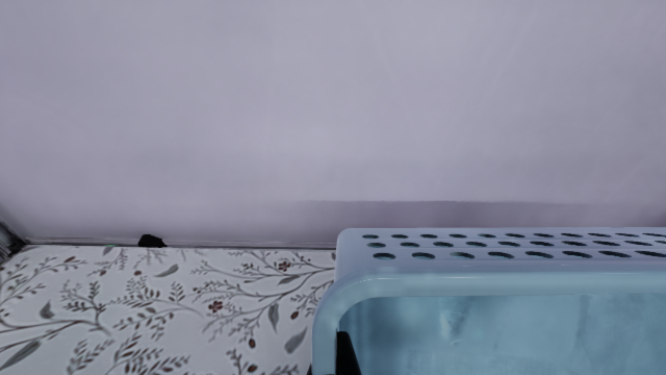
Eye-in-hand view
closest to cam between point (633, 268) and point (256, 38)?
Answer: I'd say point (633, 268).
What's the depth of point (219, 354) in this frame? Round it.
Answer: 25 centimetres.
How far is point (153, 307) away from point (219, 354)? Round it.
Answer: Best guess: 10 centimetres.
Tell me the distance between the camera and point (126, 92). Round it.
Answer: It's about 25 centimetres away.
What's the z-distance of point (183, 171) from the camera? Round it.
Answer: Point (183, 171) sits about 31 centimetres away.
Distance of point (360, 188) from the lens? Round it.
Answer: Roughly 33 centimetres.
